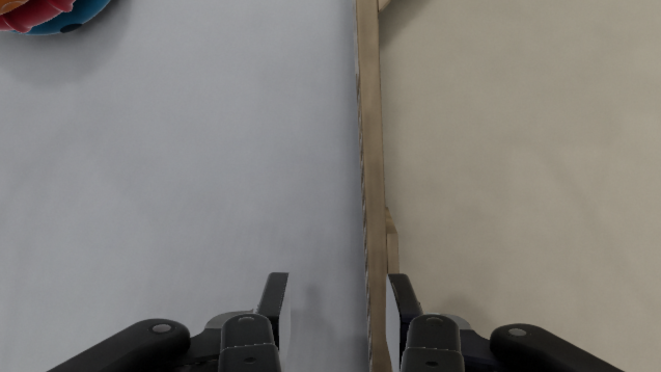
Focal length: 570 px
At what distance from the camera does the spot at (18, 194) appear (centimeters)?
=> 30.9
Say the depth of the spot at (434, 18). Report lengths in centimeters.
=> 28.6
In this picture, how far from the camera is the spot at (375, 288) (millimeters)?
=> 260
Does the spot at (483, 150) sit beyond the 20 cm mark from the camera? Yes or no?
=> yes
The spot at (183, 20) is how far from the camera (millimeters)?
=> 291
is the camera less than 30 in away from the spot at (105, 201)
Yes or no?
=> yes
